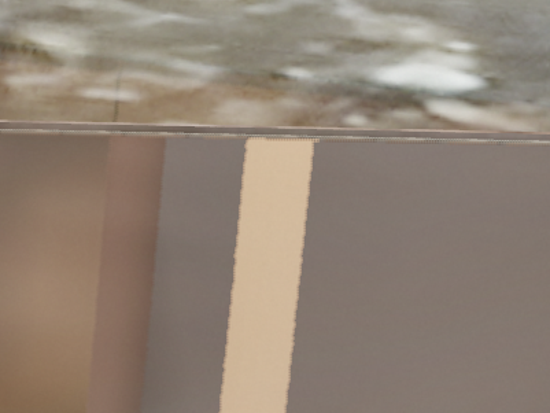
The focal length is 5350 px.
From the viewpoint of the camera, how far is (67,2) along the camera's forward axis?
55.8 centimetres

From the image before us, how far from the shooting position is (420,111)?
0.537 metres

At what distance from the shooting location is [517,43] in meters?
0.558

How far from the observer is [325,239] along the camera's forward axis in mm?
470

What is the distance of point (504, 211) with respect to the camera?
1.573 feet

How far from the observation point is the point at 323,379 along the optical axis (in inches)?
17.38

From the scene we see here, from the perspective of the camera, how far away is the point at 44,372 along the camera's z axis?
0.437 metres

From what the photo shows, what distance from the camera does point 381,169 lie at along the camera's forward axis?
48.6 centimetres

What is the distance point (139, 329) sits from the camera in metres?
0.447
